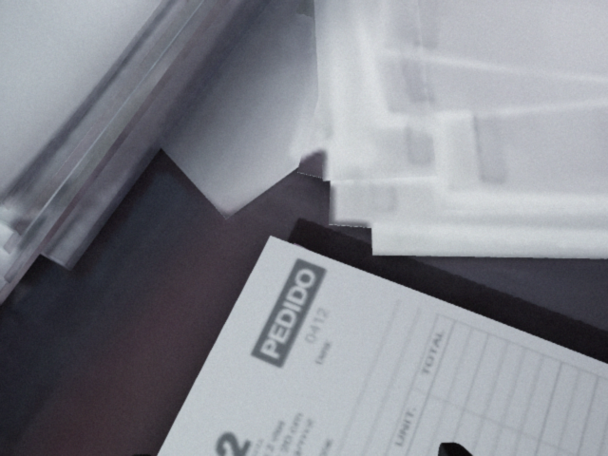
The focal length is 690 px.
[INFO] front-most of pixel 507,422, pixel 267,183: Pixel 507,422
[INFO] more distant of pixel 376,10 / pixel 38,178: Pixel 376,10
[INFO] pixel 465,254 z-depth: 9.0 inches
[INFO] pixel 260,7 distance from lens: 11.0 inches
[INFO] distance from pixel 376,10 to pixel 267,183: 3.2 inches
